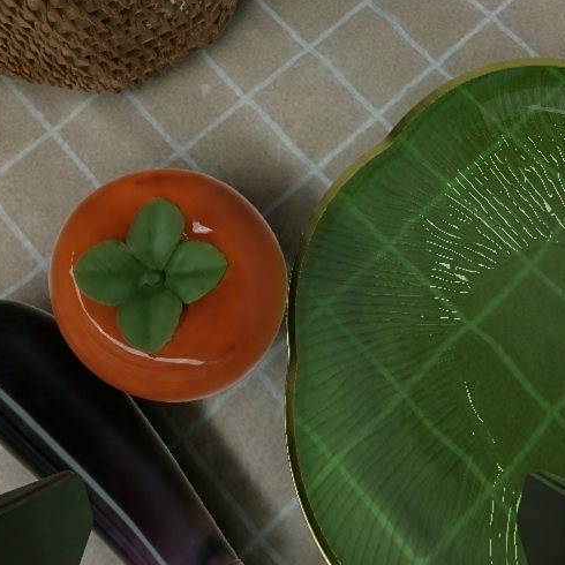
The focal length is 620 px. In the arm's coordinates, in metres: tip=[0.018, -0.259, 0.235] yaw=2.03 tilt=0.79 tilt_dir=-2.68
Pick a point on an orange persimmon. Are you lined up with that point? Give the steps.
Orange persimmon: pixel (144, 242)
Spot straight below the gripper: (311, 428)
Error right in the image ≈ -0.058 m
Error up in the image ≈ 0.063 m
Image right, in the arm's axes = (cos(yaw), sin(yaw)) = (cos(2.03), sin(2.03)) = (-0.443, 0.896)
Image up, in the arm's axes = (-sin(yaw), cos(yaw)) = (-0.896, -0.443)
Move = error right × image right + error up × image up = -0.058 × (-0.443, 0.896) + 0.063 × (-0.896, -0.443) = (-0.031, -0.080) m
Target = tip + move = (0.018, -0.259) + (-0.031, -0.080) = (-0.013, -0.339) m
Distance to move = √((-0.031)² + (-0.080)²) = 0.086 m
Lined up (within 0.02 m)? 0.086 ≥ 0.02, so no
